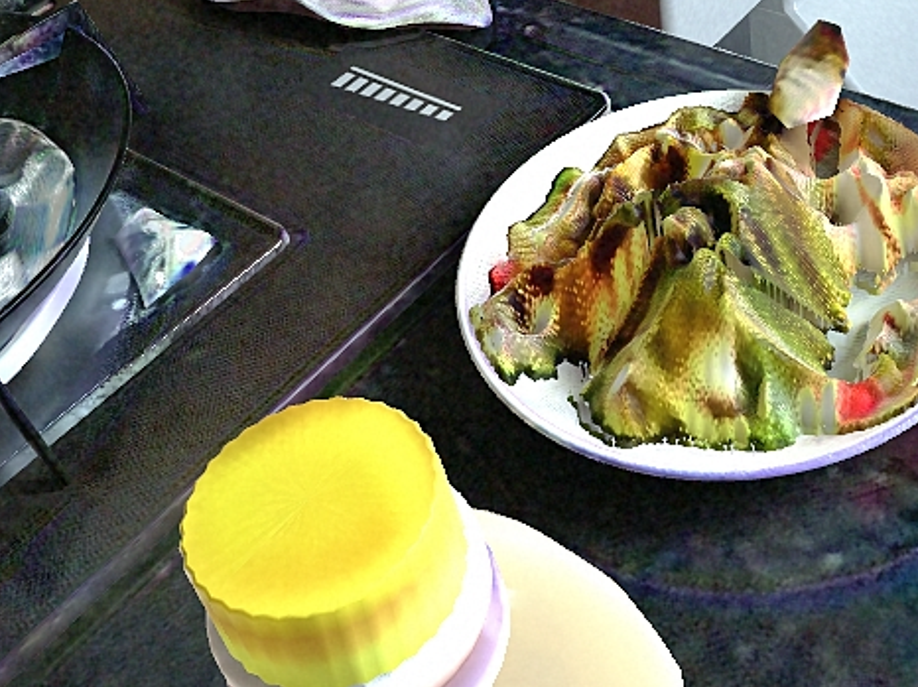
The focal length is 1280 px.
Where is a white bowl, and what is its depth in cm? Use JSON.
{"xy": [564, 160], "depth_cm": 46.5}
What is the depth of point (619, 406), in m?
0.369
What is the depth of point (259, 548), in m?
0.133
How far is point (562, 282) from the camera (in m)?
0.406
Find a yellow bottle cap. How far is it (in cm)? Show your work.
Location: (282, 552)
Edge pixels: (260, 421), (397, 667)
Size in the image = sqrt((397 - 260)^2 + (667 - 421)^2) = 282 px
Physical size ≈ 3.1 cm
Depth = focal length * physical size / size in the image = 1280 * 3.1 / 282 = 14.1 cm
